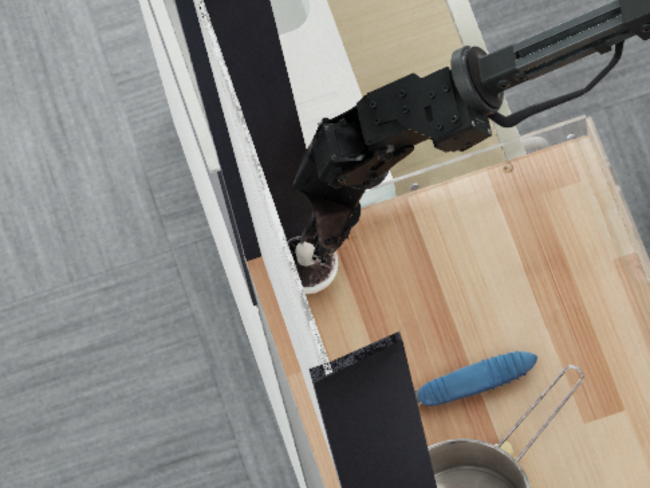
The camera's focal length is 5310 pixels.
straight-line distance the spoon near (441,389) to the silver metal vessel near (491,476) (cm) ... 8
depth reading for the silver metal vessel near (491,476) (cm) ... 373
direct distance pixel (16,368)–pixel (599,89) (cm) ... 55
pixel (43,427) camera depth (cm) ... 442
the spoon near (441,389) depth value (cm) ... 377
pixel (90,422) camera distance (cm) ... 441
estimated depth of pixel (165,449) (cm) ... 439
